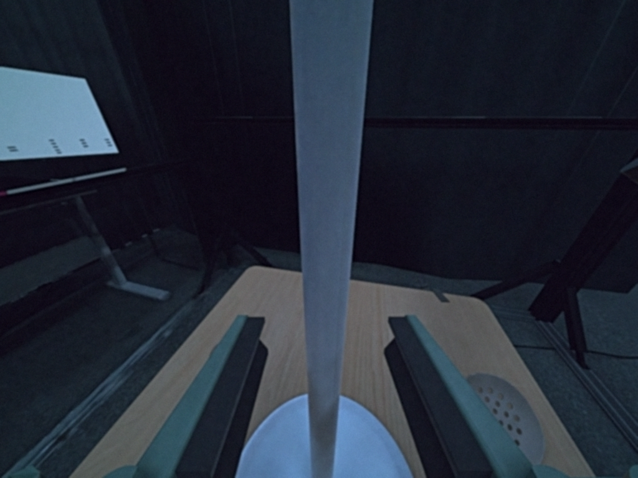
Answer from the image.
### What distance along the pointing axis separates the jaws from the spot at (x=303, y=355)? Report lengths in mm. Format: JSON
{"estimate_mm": 202}

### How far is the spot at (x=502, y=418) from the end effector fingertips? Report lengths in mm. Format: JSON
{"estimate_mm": 349}

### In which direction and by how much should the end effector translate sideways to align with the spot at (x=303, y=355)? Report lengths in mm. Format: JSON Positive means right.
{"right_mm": -31}

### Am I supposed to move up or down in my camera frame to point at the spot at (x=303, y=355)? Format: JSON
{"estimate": "down"}

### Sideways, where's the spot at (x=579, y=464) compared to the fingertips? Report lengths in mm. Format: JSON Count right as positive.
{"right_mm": 312}

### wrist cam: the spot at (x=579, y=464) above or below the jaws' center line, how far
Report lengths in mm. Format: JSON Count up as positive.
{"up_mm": -268}

